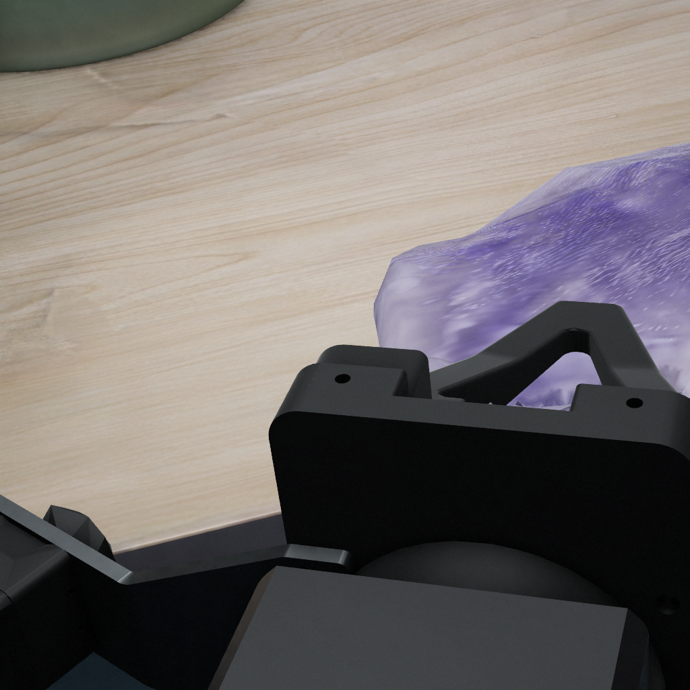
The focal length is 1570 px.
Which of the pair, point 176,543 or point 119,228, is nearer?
point 176,543

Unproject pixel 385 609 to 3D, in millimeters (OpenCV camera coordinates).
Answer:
(6, 37, 220)

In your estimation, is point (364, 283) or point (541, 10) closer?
point (364, 283)

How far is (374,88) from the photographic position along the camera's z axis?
0.576m

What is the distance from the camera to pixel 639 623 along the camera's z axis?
0.215m

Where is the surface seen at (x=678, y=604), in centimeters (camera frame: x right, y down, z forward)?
(5.1, 4.0, 24.1)

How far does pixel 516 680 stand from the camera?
0.206m

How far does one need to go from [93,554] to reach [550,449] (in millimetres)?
90

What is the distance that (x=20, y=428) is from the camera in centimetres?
42.6

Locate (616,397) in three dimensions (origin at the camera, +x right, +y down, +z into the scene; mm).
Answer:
(40, 8, 233)

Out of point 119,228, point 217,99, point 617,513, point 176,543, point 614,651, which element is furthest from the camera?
point 217,99

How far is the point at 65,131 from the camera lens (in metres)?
0.574

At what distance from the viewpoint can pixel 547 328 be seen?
12.66 inches

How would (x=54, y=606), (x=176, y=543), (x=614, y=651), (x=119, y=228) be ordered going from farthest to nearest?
(x=119, y=228), (x=176, y=543), (x=54, y=606), (x=614, y=651)

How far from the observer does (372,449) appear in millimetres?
239

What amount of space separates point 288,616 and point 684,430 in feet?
0.205

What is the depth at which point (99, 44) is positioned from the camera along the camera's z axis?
0.616 metres

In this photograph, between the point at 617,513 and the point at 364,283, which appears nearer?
the point at 617,513

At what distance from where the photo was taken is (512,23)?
24.00 inches

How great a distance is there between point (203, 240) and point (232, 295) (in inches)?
1.40

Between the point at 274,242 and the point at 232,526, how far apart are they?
0.435 feet

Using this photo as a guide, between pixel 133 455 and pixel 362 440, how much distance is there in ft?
0.598

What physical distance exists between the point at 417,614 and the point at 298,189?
31.4cm
